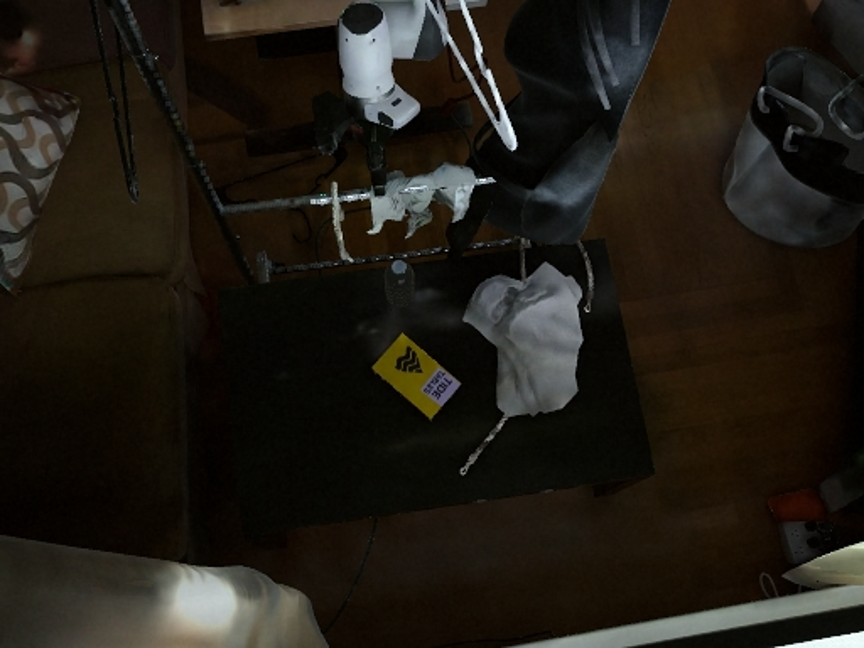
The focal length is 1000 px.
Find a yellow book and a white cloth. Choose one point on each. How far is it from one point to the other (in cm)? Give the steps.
Yellow book: pixel (427, 399), depth ≈ 219.0 cm
White cloth: pixel (540, 336), depth ≈ 220.9 cm
Offset across the image ≈ 28.5 cm
Depth offset = 220.9 - 219.0 = 1.9 cm
Straight-line distance = sqrt(offset across the image^2 + depth offset^2) = sqrt(28.5^2 + 1.9^2) = 28.6 cm
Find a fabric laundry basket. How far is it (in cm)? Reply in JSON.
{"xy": [807, 151], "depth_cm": 248.9}
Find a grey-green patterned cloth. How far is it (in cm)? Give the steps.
Location: (385, 210)
Opposite edges: (371, 209), (472, 191)
Size in the image = sqrt((472 - 371)^2 + (209 - 191)^2) = 103 px
Physical size ≈ 19.6 cm
Depth = focal length * physical size / size in the image = 1000 * 19.6 / 103 = 190.3 cm
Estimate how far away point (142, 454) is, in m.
2.15
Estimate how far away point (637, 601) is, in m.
2.55
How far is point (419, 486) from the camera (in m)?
2.16
